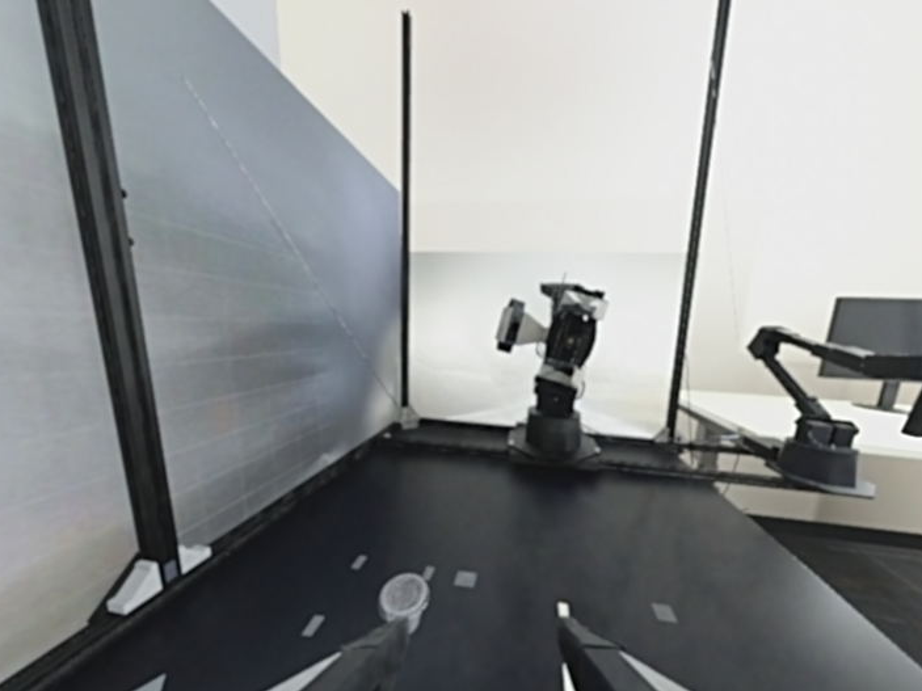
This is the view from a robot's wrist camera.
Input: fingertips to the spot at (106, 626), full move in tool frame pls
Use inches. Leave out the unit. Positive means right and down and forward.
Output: [-13.3, +4.7, +5.7]
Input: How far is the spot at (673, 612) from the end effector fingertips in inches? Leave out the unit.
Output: 12.6
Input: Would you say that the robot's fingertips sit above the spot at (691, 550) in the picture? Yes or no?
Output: no
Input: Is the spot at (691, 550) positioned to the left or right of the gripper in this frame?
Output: right
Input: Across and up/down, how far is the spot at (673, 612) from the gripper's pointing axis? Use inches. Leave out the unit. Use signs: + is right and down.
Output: [+7.9, +5.9]
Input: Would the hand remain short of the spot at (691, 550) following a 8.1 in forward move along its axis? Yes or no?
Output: yes
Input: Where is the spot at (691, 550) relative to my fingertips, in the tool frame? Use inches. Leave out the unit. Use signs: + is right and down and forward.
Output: [+11.2, +5.3, +11.5]
